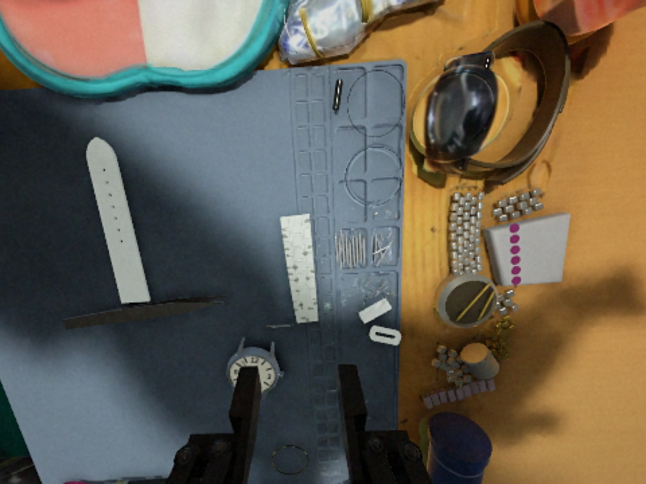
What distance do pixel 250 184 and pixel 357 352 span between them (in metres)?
0.135

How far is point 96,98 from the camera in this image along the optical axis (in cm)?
14.5

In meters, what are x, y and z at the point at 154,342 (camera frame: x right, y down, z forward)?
(-0.116, 0.069, 0.185)

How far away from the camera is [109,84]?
0.135 meters

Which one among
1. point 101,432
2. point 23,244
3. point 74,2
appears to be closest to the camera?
point 74,2

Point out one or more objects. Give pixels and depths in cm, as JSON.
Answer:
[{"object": "light grey block", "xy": [517, 264], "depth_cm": 18.3}, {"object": "white strap", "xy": [124, 257], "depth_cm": 16.4}, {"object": "black watch", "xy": [473, 88], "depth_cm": 13.9}]

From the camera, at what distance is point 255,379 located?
0.349 ft

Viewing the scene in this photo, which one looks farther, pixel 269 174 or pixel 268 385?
pixel 268 385

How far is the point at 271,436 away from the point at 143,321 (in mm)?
128

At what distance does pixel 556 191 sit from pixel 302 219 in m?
0.154

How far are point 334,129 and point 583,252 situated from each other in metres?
0.176

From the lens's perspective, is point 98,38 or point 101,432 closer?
point 98,38

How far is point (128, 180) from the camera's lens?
0.515 ft

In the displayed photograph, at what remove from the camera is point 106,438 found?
202 mm

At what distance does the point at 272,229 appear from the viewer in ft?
0.565

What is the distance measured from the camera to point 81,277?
169 mm

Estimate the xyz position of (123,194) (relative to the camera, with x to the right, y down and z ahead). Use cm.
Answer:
(-11.6, -2.8, 15.5)

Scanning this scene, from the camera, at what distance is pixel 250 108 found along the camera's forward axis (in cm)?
15.4
